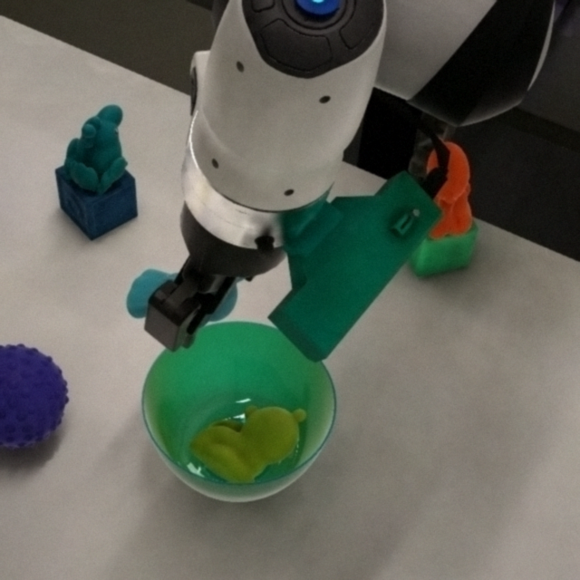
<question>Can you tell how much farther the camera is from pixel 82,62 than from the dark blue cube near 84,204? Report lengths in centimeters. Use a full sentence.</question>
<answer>The range offset of pixel 82,62 beyond the dark blue cube near 84,204 is 19.3 centimetres.</answer>
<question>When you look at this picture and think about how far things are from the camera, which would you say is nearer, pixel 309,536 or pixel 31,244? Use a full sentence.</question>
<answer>Measured from the camera, the closer of pixel 309,536 and pixel 31,244 is pixel 309,536.</answer>
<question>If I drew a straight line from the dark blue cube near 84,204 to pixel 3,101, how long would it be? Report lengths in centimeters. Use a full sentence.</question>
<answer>A straight line from the dark blue cube near 84,204 to pixel 3,101 would be 22.1 centimetres long.</answer>
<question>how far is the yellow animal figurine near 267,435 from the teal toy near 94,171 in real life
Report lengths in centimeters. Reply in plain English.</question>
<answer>Straight-line distance, the teal toy near 94,171 to the yellow animal figurine near 267,435: 29.7 centimetres.</answer>
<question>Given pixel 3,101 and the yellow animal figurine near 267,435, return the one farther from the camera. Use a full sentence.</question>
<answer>In terms of distance to the camera, between pixel 3,101 and the yellow animal figurine near 267,435 the larger belongs to pixel 3,101.</answer>
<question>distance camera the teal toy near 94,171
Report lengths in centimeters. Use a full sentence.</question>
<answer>Measured from the camera, the teal toy near 94,171 is 104.9 centimetres away.</answer>
